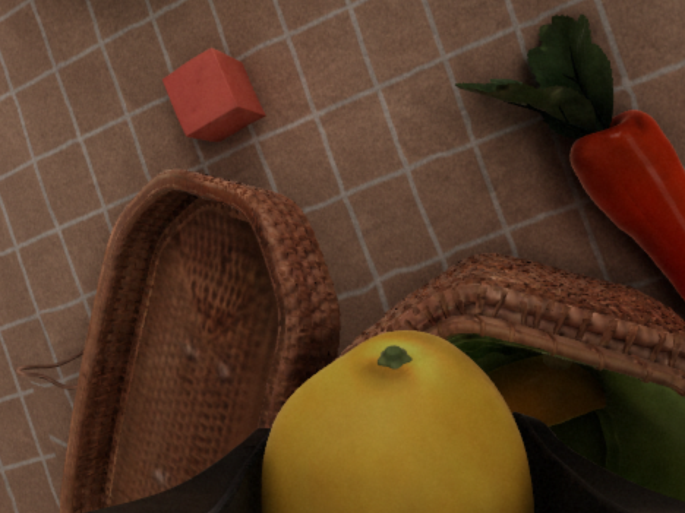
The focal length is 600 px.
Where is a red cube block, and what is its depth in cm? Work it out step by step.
Position in the image: (214, 113)
Edges: (193, 57), (231, 134)
Apparent size = √((231 − 193)² + (134 − 57)²) = 86 px
Real size ≈ 4.7 cm
Depth = focal length × real size / apparent size = 600 × 4.7 / 86 = 32.8 cm
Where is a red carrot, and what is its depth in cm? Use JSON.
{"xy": [608, 171], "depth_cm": 26.3}
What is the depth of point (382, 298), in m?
0.34
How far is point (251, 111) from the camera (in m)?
0.33
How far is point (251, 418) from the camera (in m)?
0.29
